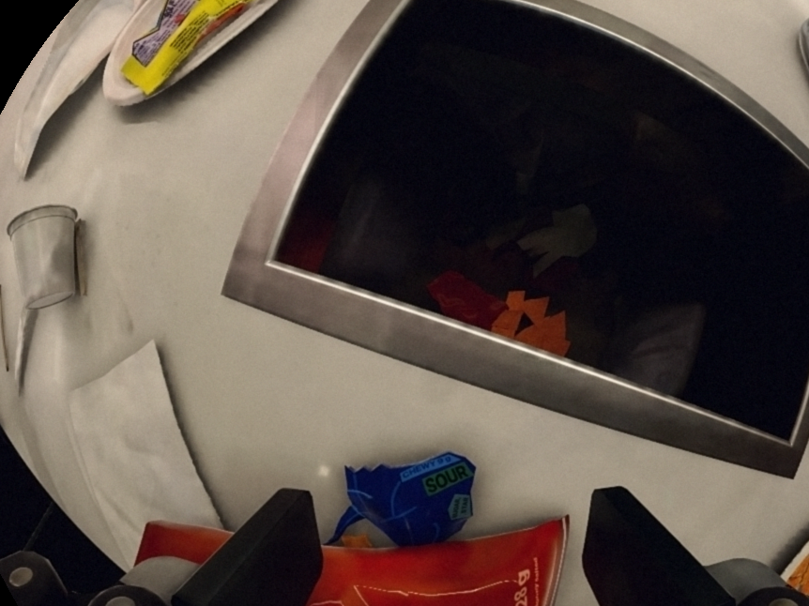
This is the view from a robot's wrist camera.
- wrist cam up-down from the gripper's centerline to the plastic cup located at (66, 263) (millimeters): up by 78
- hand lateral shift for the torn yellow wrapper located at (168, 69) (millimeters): left by 134
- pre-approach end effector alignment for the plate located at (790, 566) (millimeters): right by 193, then down by 93
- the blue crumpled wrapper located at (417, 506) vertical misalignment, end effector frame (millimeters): down by 17
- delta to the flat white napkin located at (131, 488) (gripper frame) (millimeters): left by 162, then down by 37, then forward by 43
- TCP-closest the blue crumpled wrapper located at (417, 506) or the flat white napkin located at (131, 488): blue crumpled wrapper
